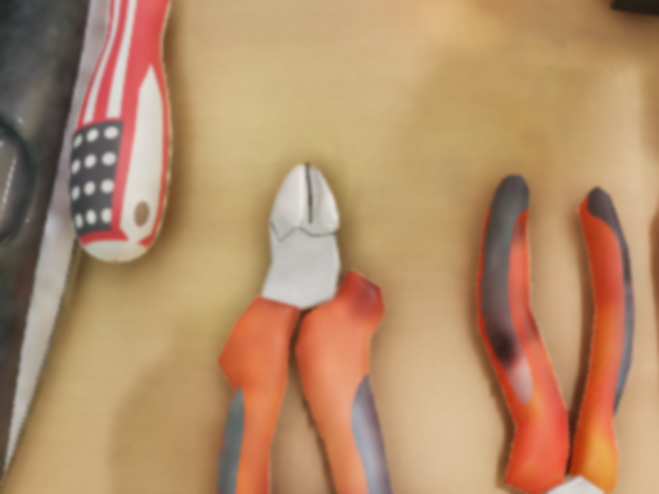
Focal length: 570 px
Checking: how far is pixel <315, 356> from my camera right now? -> 0.183m.
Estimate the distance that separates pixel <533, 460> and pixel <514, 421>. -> It comes to 0.016m.
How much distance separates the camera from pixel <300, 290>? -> Close to 0.188m.
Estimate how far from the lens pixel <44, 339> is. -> 0.191m or so.
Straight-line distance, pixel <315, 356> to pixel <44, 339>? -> My estimate is 0.101m.
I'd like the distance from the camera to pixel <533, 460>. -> Estimated at 0.173m.
